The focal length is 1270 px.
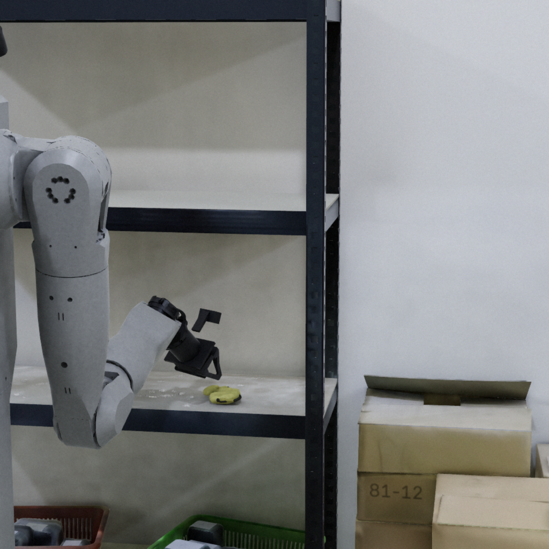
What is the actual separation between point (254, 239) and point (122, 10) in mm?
617

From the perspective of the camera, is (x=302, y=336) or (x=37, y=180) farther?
(x=302, y=336)

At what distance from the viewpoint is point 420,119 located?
2744mm

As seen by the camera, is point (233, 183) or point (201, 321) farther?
point (233, 183)

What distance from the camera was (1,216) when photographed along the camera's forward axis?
6.284 ft

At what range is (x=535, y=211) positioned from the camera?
107.89 inches

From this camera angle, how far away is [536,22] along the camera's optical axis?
2.672 meters

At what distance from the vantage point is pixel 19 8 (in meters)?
2.526

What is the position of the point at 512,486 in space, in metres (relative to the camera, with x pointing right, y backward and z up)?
(0.477, -2.548, -0.425)

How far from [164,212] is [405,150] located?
22.27 inches

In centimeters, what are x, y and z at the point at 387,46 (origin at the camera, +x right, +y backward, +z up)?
(24.3, -272.8, 48.9)

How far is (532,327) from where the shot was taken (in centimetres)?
278.5

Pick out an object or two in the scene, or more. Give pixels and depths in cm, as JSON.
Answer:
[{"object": "cardboard box", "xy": [428, 436], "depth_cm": 260.4}]

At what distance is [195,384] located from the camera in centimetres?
282.1

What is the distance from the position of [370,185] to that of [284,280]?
28.7 cm

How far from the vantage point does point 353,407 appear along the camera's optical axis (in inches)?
113.33

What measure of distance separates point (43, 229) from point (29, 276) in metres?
1.044
